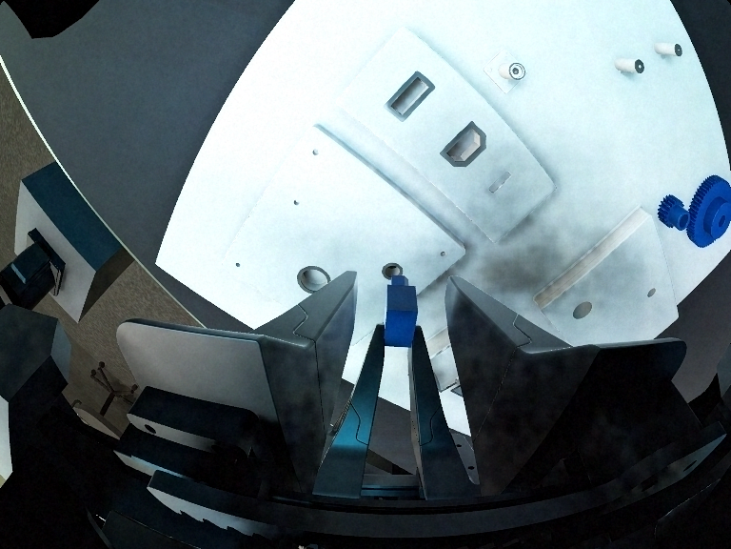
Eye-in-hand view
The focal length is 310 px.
1. How far do you reckon the blue block seen at (394, 320) is from the surface at (411, 97)? I need it in inches. Just the number.
4.2
2. What depth does the camera see the blue block seen at (394, 320) at? I need it in inches. Just the number.
4.8
3. What distance separates the surface at (144, 138) from the camera? I need it in inches. Just the number.
6.1
4. depth of the surface at (405, 435)
I need it in inches. Just the number.
13.5
5. What's the camera depth reading for the surface at (563, 429)? I need it in inches. Just the number.
1.7
6. For this image, determine the depth of the surface at (345, 132). I need it in inches. Just the number.
5.8
7. How far back from the lens is the surface at (411, 97)? I need it in inches. Just the number.
5.4
8. How much distance separates the camera from the surface at (309, 20)? I need it in inches. Just the number.
4.5
